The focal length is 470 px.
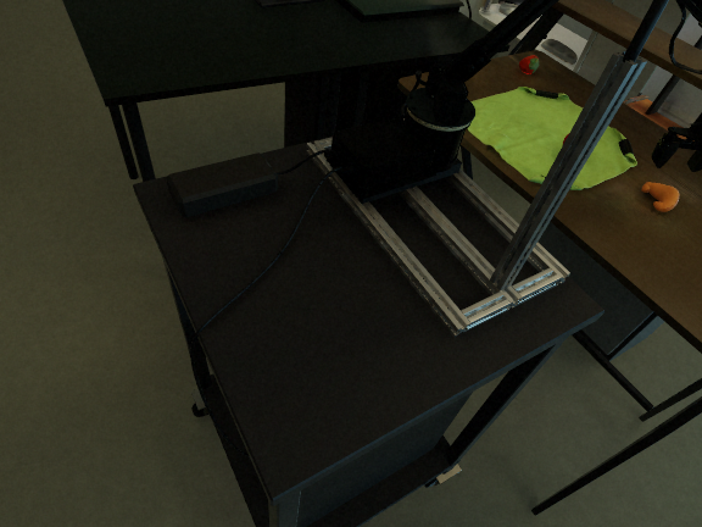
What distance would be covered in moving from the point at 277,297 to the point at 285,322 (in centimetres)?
3.8

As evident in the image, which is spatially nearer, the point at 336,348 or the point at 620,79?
the point at 620,79

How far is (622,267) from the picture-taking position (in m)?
0.69

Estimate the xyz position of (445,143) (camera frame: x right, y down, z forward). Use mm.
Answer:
(133, -170, 664)

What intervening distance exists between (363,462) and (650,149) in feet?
2.64

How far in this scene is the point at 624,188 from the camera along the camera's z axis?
2.710 feet

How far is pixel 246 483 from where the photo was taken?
970 mm

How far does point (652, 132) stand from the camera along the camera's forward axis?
3.171 ft

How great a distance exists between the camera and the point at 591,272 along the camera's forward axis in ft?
4.47

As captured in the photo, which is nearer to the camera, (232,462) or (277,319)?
(277,319)

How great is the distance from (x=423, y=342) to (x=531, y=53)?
3.052ft

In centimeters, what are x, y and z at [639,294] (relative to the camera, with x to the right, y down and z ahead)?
(41.1, 4.5, 67.3)

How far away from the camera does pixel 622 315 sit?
4.337ft

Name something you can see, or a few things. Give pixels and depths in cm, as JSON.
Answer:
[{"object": "orange toy croissant", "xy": [658, 192], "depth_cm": 80.1}]

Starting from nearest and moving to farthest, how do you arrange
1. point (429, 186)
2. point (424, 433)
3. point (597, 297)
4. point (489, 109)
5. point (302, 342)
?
point (302, 342) < point (429, 186) < point (424, 433) < point (489, 109) < point (597, 297)

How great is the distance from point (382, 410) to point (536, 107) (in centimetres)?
76.6

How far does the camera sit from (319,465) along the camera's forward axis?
17.36 inches

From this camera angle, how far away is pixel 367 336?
54.1cm
